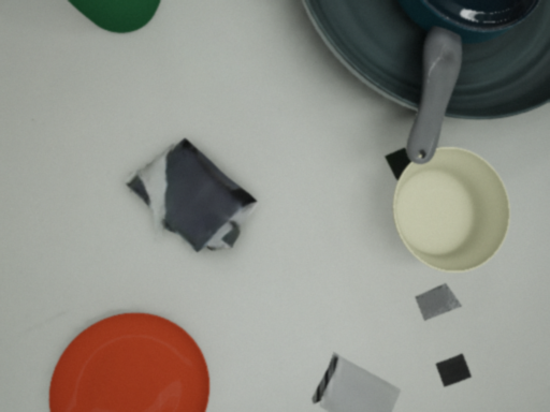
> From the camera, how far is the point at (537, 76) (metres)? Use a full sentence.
The distance between the lens and the point at (537, 76) is 0.40 m.
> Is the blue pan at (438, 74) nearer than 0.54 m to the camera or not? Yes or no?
yes
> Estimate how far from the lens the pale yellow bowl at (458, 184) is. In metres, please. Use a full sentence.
The estimated depth of the pale yellow bowl at (458, 184) from the camera is 0.39 m.
